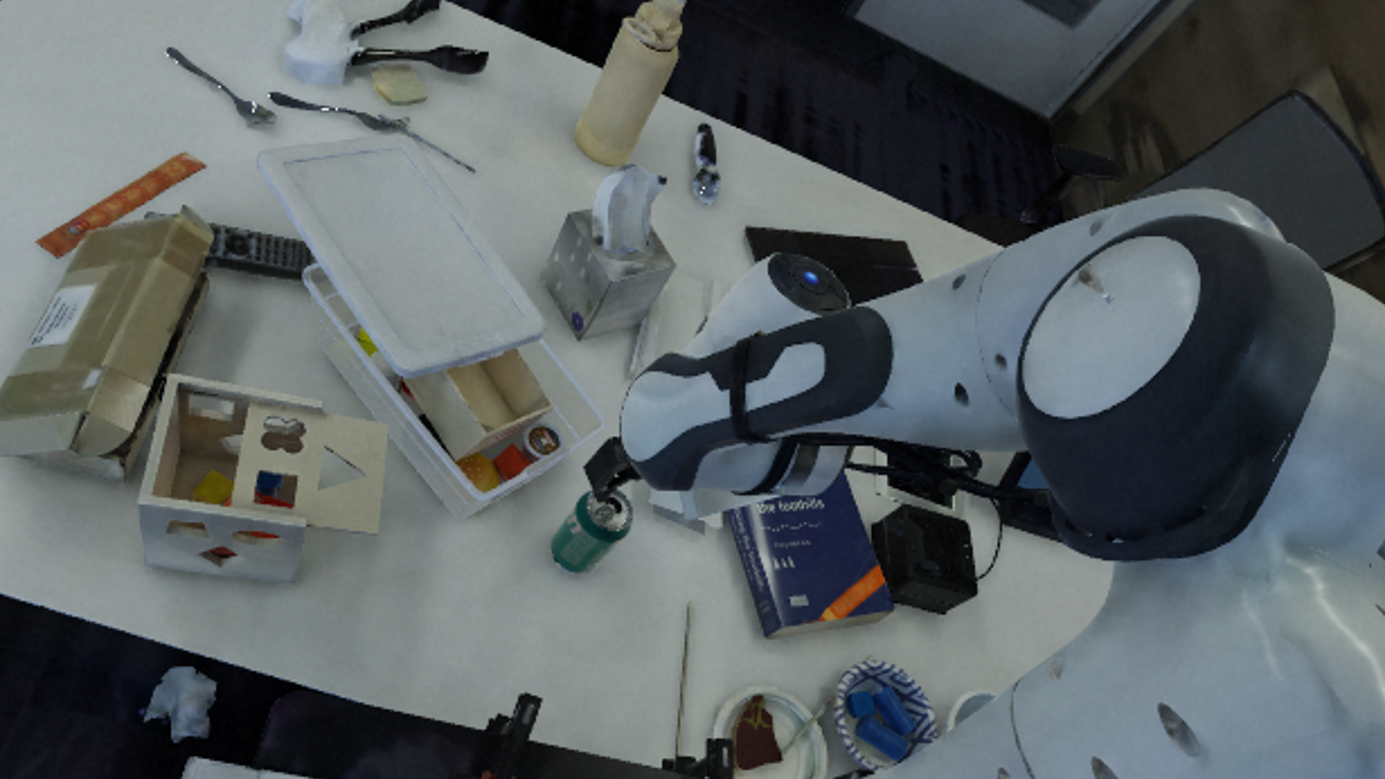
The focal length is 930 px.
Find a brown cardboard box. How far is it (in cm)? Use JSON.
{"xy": [152, 271], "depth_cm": 92.3}
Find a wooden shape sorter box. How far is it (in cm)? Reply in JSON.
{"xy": [190, 433], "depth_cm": 94.0}
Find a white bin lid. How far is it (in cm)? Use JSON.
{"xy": [417, 298], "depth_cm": 103.3}
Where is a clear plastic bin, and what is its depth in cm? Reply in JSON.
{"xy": [417, 442], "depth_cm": 101.6}
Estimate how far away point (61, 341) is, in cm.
90.1
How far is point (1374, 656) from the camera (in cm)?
28.2
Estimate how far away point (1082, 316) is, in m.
0.311
